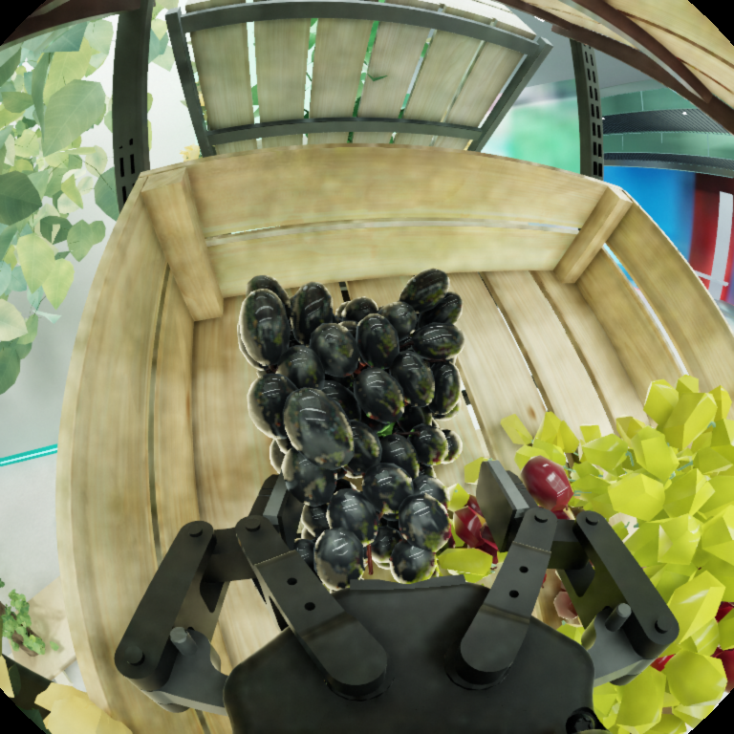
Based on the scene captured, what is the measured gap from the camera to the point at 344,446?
0.100 meters

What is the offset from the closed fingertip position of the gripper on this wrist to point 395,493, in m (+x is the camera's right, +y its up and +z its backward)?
(-0.001, 0.003, 0.027)

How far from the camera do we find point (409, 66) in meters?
0.326

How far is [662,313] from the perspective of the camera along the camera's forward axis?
237 mm

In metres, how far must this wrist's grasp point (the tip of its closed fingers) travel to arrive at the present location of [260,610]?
0.131

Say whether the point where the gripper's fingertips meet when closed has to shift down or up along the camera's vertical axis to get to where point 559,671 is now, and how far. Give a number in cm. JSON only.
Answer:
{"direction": "down", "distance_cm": 1.6}

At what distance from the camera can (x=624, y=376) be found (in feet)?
0.955

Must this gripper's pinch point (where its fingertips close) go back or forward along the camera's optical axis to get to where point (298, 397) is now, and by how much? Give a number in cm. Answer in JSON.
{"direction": "back", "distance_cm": 4.6}

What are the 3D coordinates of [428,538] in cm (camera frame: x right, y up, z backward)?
(2.2, -6.2, -10.9)

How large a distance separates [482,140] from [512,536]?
23.85 inches

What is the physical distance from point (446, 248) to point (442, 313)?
14.9cm

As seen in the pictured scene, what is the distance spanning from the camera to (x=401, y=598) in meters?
0.070

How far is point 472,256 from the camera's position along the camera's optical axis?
1.011 feet

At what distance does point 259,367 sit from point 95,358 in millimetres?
73

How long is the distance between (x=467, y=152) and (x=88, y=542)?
0.303 meters

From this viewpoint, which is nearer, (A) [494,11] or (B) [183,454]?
(B) [183,454]

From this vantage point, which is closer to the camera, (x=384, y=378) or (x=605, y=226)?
(x=384, y=378)

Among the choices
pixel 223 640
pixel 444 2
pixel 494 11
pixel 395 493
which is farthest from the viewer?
pixel 494 11

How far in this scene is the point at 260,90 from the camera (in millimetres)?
327

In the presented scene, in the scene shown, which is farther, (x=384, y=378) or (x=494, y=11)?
(x=494, y=11)

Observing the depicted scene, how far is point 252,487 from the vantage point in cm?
20.4

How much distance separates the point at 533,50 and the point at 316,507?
577 mm

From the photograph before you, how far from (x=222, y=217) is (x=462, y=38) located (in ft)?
1.315

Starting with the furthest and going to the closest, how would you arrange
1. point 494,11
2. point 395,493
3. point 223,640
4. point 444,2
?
point 494,11, point 444,2, point 223,640, point 395,493

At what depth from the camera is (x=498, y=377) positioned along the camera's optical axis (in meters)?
0.269

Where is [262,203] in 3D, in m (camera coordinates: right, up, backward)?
(-0.072, 0.114, -0.206)

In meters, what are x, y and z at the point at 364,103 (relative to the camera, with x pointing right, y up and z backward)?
(-0.004, 0.390, -0.391)
